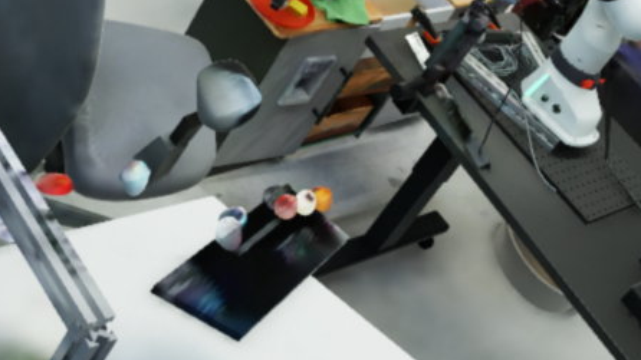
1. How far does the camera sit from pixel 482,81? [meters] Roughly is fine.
Depth: 3.0 metres.
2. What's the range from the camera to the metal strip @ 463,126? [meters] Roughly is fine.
Looks like 2.8 metres.
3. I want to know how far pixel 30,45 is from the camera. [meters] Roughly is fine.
About 2.4 metres from the camera.
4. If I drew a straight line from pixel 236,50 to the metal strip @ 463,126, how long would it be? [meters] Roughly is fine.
I get 0.7 metres.
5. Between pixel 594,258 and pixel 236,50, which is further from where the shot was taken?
It would be pixel 236,50.
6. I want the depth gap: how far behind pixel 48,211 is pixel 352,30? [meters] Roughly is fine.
Pixel 352,30 is farther by 1.5 metres.
